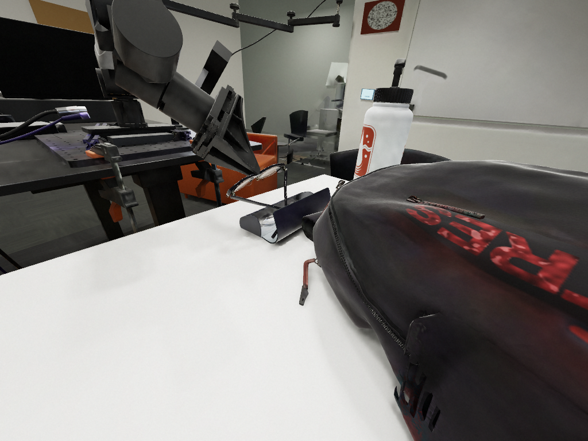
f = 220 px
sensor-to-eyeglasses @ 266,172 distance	39.7cm
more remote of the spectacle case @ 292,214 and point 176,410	the spectacle case @ 292,214
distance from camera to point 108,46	27.0cm
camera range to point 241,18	88.4cm
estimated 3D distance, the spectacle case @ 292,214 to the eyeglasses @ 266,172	9.6cm
